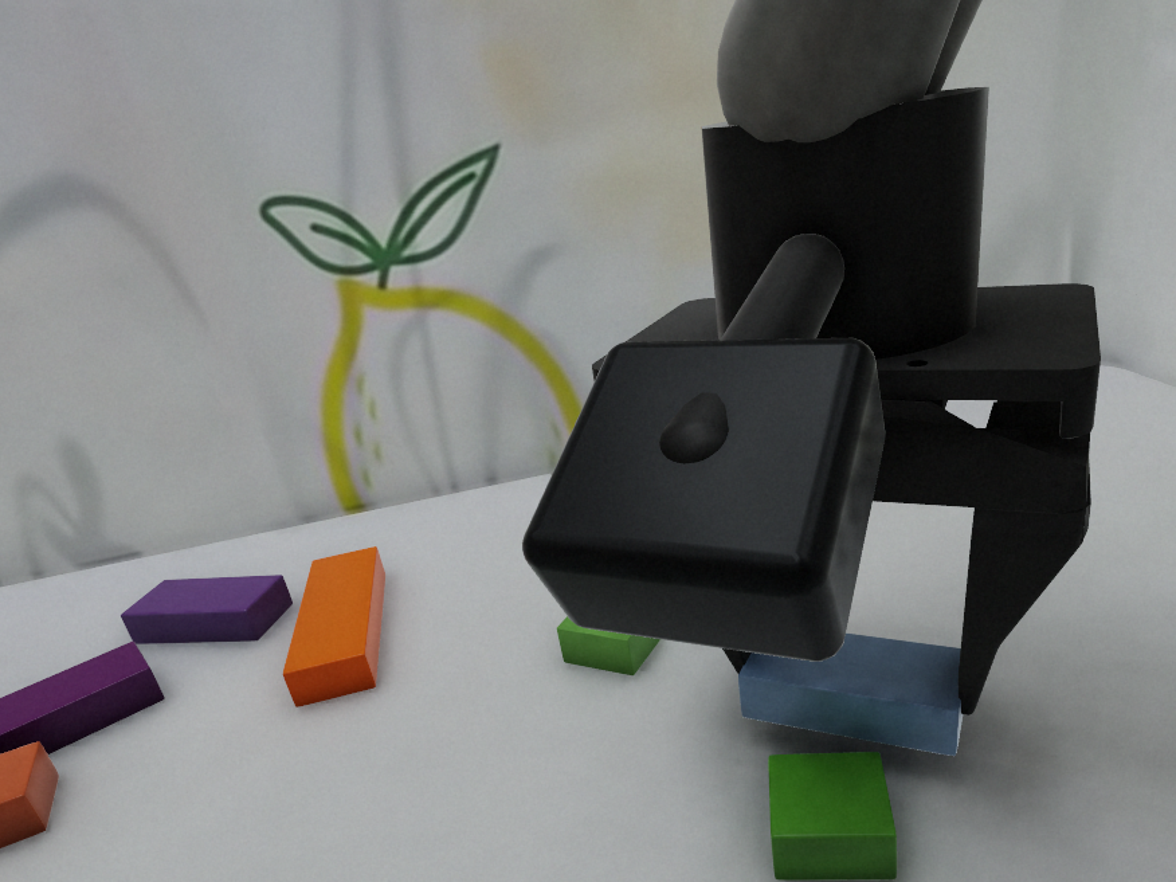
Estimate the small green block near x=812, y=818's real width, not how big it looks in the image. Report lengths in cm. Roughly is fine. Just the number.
3

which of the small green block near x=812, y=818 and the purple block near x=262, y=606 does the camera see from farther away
purple block

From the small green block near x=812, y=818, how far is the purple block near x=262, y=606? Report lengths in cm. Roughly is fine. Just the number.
24

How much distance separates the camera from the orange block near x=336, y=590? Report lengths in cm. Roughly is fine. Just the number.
33

